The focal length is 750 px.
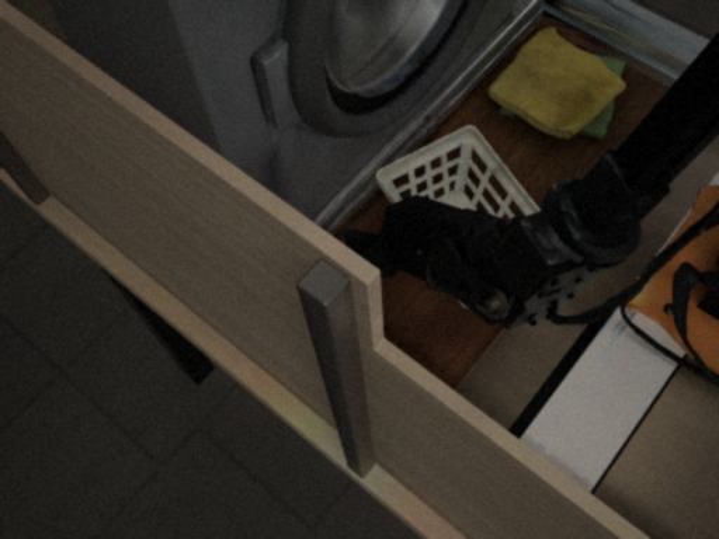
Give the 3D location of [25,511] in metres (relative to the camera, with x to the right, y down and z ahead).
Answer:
(-0.640, 0.465, 1.447)

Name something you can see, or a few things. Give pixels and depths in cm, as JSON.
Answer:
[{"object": "white plastic basket", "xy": [405, 166], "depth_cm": 65.6}, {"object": "yellow cloth", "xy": [553, 77], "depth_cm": 73.8}]

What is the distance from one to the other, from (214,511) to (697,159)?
3.446 ft

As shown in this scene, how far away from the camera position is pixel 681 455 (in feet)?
2.350

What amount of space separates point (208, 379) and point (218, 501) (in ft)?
0.811

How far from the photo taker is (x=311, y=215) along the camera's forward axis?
2.124ft

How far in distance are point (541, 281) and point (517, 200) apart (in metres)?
0.293

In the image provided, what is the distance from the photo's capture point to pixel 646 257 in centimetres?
81.1

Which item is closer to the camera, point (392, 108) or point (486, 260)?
point (486, 260)

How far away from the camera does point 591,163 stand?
0.713 metres

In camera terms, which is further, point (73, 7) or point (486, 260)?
point (73, 7)

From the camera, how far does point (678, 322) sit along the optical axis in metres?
0.489

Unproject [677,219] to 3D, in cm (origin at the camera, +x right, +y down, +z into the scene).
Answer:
(35.0, -5.5, 83.0)

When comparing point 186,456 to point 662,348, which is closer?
point 662,348

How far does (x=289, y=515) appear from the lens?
142.0 cm

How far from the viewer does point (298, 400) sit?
75.8 centimetres

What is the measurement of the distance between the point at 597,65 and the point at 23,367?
1325 mm

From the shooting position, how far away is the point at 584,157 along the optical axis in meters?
0.716
